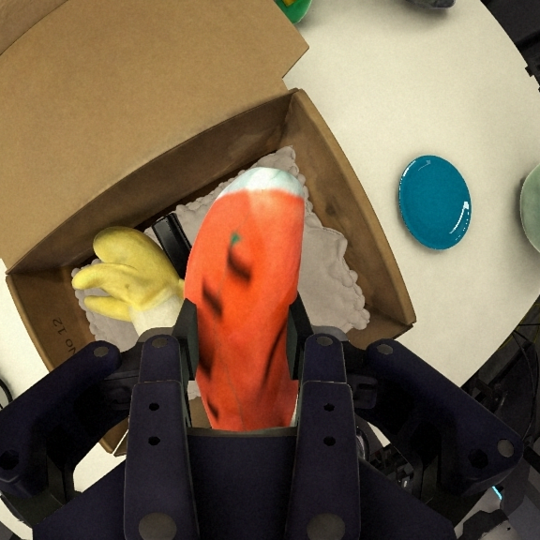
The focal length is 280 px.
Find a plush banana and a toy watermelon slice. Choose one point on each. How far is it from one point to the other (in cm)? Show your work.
Plush banana: pixel (142, 292), depth ≈ 18.2 cm
Toy watermelon slice: pixel (240, 245), depth ≈ 9.5 cm
Offset in the image plane ≈ 7.3 cm
Depth offset = 18.2 − 9.5 = 8.7 cm
Distance = √(offset in the image plane² + depth offset²) = √(7.3² + 8.7²) = 11.4 cm
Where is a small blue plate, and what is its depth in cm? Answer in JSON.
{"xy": [437, 204], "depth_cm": 24.0}
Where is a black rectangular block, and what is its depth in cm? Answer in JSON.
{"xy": [171, 225], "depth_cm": 20.4}
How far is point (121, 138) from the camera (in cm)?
13.3
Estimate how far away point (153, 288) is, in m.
0.184
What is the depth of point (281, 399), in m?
0.110
